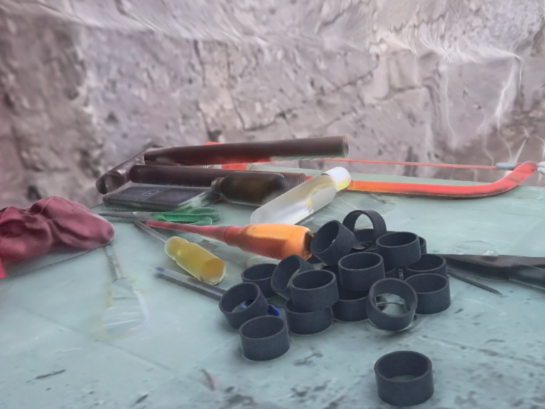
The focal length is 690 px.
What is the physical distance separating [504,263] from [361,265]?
96 millimetres

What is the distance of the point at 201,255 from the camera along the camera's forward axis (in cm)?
52.8

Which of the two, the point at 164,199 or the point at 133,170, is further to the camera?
the point at 133,170

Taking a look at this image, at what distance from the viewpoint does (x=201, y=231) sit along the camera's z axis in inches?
23.47

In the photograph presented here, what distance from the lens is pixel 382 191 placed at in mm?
664

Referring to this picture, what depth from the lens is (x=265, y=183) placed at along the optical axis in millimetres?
665

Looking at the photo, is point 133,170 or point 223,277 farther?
point 133,170

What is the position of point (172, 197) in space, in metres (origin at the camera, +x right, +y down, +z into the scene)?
(-0.105, -0.008, 0.723)

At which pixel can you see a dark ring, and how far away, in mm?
[250, 290], 466 mm

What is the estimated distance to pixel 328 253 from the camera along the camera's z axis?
0.475 meters

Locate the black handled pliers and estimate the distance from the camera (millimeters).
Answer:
(515, 269), 451 millimeters

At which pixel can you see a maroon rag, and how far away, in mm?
(53, 216), 648 mm

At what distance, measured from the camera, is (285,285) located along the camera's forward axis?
19.27 inches

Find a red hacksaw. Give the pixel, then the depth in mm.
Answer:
[497,187], 610 mm

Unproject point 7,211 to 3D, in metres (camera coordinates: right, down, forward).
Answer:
(-0.245, 0.006, 0.639)

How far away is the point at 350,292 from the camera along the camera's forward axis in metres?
0.461

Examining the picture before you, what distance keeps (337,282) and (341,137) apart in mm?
288

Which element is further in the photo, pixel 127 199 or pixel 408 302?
pixel 127 199

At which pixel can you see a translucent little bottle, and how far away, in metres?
[287, 206], 0.601 metres

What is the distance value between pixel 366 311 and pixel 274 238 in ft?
0.345

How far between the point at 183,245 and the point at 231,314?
12.8 centimetres

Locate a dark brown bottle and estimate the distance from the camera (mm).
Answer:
(240, 187), 684 mm

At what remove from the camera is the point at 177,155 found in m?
0.783
